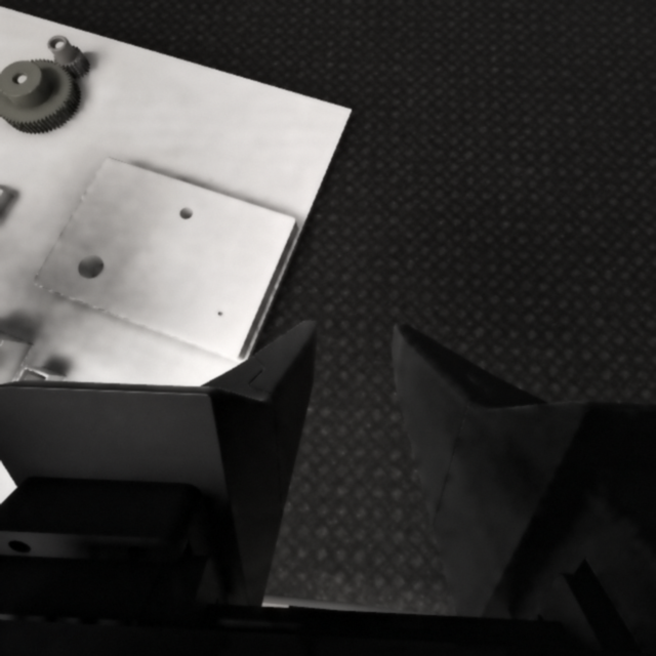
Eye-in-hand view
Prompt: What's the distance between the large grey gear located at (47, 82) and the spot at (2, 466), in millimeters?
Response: 282mm

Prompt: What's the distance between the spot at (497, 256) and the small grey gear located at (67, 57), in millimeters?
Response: 369mm

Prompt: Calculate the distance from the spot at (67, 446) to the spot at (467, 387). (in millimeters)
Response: 64mm

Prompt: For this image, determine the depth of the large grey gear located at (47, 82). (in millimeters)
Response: 253mm

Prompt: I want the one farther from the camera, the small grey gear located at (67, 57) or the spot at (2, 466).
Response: The small grey gear located at (67, 57)

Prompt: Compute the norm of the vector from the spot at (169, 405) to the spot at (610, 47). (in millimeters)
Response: 435mm

